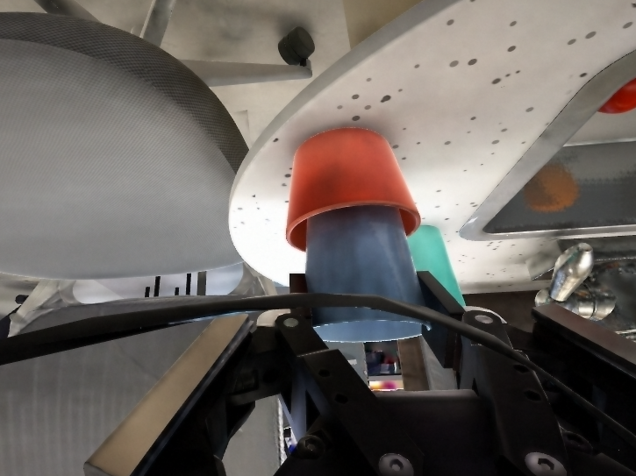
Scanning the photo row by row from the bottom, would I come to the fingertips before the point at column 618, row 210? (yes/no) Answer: yes
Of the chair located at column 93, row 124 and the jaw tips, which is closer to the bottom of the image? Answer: the jaw tips
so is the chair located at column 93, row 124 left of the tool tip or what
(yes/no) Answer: yes
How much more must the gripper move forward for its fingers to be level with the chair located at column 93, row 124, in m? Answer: 0.150 meters
